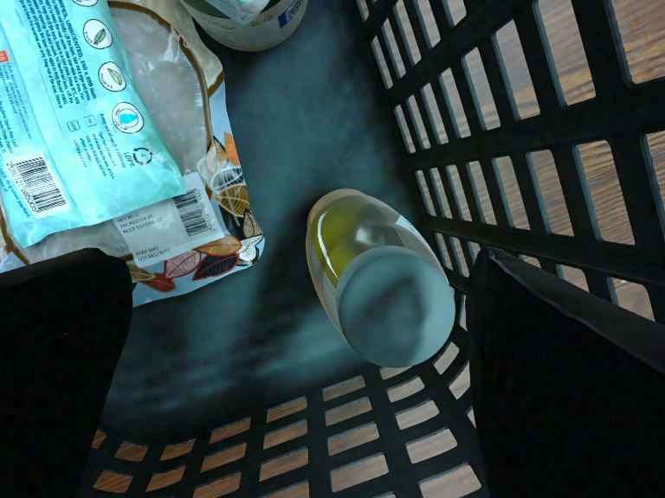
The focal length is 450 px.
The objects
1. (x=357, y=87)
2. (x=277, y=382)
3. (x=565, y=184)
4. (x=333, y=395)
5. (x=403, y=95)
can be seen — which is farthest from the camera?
(x=333, y=395)

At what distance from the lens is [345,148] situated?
0.871 feet

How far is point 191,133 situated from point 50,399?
0.185 m

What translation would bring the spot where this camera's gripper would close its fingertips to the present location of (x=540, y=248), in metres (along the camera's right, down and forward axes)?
(0.073, -0.006, 0.060)

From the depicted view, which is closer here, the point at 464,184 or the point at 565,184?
the point at 565,184

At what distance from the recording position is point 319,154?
10.45 inches

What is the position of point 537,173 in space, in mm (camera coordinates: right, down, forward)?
(136, -50, 299)

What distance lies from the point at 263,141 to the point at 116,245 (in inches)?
3.87

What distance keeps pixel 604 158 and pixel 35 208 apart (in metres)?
0.331

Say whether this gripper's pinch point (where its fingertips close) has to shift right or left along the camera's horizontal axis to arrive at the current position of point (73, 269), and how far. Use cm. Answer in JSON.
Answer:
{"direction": "left", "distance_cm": 3.1}

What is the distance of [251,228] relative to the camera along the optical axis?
24.5 cm

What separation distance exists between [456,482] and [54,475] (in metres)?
0.328

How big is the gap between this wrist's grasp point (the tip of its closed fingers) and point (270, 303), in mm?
197

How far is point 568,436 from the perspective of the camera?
0.054 m

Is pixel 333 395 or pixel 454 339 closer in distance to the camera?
pixel 454 339

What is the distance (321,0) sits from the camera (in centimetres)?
25.3

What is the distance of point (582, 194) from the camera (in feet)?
0.386

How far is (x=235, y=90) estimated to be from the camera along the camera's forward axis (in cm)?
25.9

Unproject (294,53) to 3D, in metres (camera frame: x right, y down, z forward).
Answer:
(-0.021, -0.111, 0.257)

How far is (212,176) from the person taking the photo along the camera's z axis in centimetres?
23.0

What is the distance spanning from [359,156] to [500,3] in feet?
0.493

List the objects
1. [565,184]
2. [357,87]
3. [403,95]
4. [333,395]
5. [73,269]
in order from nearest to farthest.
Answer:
[73,269], [565,184], [403,95], [357,87], [333,395]

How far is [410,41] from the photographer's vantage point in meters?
0.284

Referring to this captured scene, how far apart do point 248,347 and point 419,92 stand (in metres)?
0.179

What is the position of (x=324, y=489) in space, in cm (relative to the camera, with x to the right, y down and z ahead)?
(-0.3, 10.2, 19.1)

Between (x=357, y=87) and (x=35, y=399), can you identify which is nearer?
(x=35, y=399)

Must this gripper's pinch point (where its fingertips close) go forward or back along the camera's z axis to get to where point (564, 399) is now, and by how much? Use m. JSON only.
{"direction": "back", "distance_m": 0.037}
